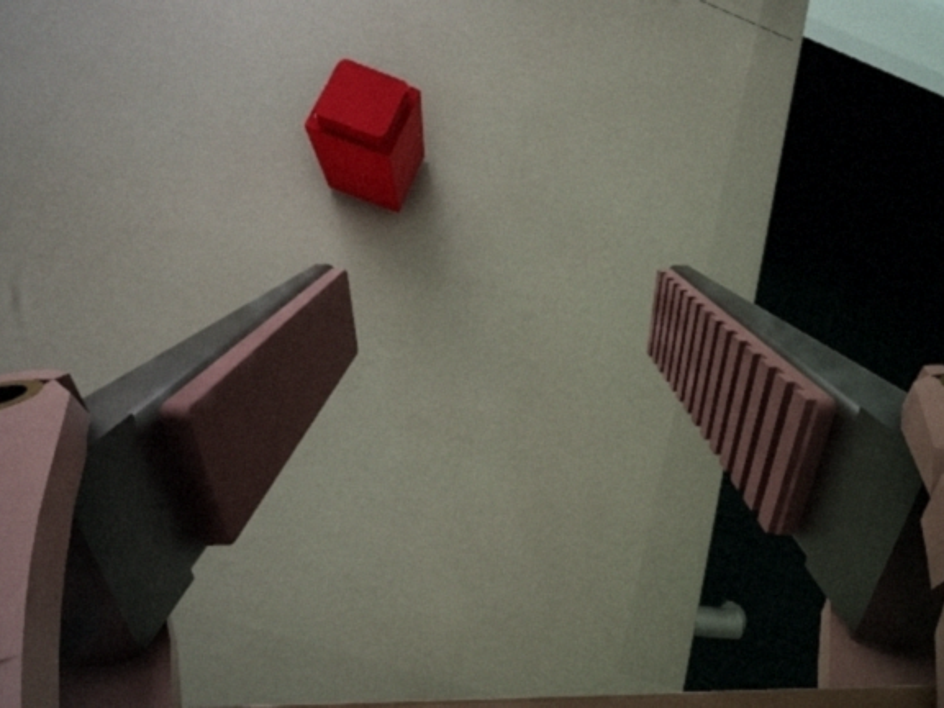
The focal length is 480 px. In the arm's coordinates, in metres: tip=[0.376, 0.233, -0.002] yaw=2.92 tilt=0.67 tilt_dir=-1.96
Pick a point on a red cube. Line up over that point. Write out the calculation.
Red cube: at (384, 127)
Going straight down, the gripper lands at: (473, 375)
Gap right in the picture ≈ -0.035 m
Gap up in the picture ≈ 0.079 m
Picture right, in the arm's axes = (cos(yaw), sin(yaw)) = (cos(2.92), sin(2.92)) = (-0.976, 0.220)
Picture up, in the arm's axes = (-sin(yaw), cos(yaw)) = (-0.220, -0.976)
Move = gap right × picture right + gap up × picture up = -0.035 × (-0.976, 0.220) + 0.079 × (-0.220, -0.976) = (0.017, -0.085) m
New position = tip + move = (0.376, 0.233) + (0.017, -0.085) = (0.393, 0.148) m
Distance to move = √(0.017² + (-0.085)²) = 0.087 m
Lined up before the move (within 0.02 m)? 0.087 ≥ 0.02, so no
